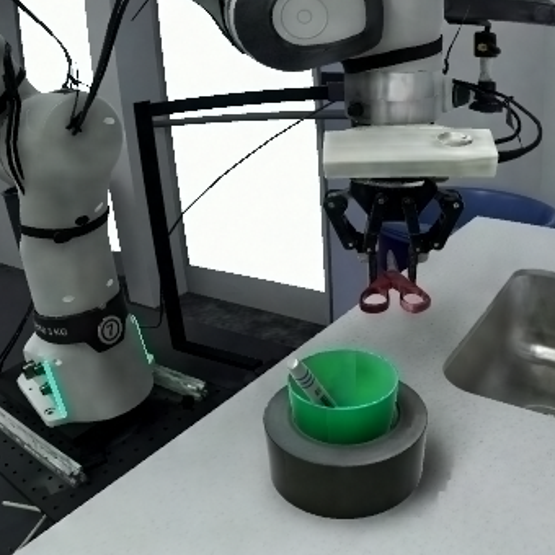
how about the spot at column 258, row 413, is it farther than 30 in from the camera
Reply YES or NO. NO
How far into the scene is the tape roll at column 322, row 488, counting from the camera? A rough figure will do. 12 in
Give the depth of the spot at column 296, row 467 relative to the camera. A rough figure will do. 13 in
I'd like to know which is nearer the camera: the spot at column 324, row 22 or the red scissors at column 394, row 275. the spot at column 324, row 22
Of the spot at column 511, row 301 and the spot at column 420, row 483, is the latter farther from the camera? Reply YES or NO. NO
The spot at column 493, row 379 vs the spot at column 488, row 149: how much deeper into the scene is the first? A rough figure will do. 14 in
